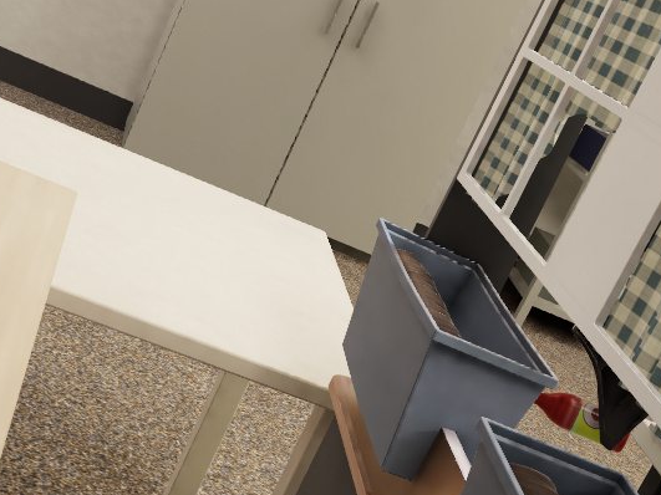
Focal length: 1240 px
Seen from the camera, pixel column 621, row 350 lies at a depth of 2.3 feet.
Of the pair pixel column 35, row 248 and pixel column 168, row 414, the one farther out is pixel column 168, row 414.
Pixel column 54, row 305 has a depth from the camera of 3.9 feet.
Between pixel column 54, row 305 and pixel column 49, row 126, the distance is 1.9 feet.
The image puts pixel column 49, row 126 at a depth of 5.6 feet.
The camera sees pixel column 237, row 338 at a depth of 4.1 feet.
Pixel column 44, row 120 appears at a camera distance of 5.6 feet.
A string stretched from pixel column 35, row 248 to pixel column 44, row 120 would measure 2.7 feet.
